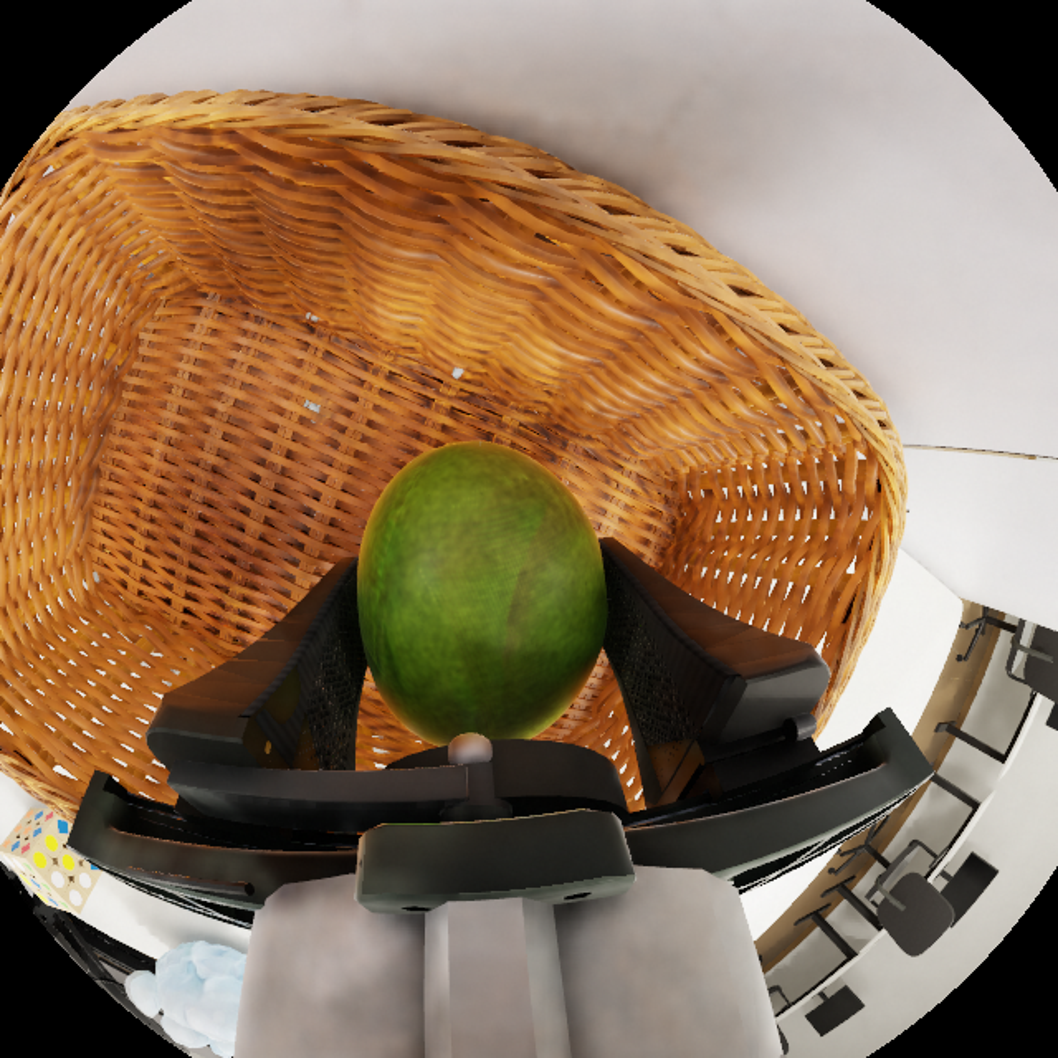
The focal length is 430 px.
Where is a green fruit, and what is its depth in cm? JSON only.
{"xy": [485, 579], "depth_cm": 8.2}
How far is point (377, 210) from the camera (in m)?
0.07
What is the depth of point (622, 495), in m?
0.15
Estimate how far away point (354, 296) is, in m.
0.10
